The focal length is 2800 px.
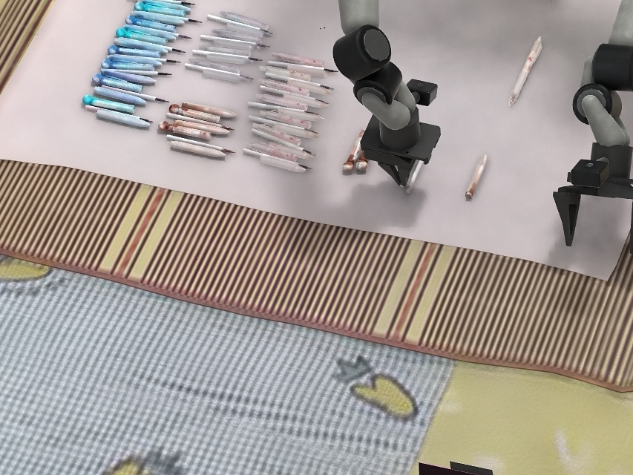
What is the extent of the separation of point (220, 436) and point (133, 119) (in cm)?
60.7

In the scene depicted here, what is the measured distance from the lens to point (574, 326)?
12.606 feet

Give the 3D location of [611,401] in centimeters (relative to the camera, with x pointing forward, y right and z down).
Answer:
(375.6, 39.6, 22.0)

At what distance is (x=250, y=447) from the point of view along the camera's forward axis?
3759 millimetres

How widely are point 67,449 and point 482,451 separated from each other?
1.836 ft

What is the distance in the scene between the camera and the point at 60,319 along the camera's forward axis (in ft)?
12.895

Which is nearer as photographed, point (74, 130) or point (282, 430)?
point (282, 430)

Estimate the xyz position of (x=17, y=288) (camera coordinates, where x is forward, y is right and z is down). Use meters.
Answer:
(3.976, -0.424, 0.072)

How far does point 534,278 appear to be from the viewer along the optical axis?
3910 millimetres

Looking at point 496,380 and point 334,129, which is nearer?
point 496,380

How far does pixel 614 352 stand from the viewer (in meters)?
3.806

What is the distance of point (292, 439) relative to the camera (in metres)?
3.763

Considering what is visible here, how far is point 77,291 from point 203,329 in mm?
197

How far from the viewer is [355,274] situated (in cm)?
394.9

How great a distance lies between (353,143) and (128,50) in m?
0.393

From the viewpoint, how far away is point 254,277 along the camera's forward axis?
155.91 inches
